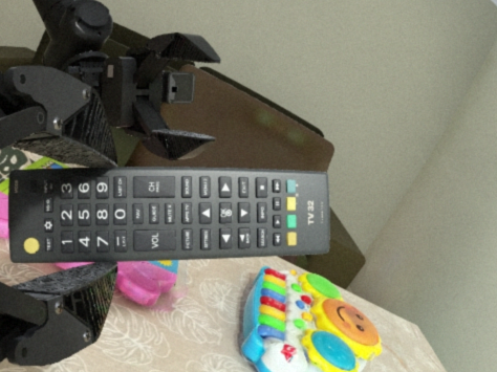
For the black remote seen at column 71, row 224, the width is 0.047 m.
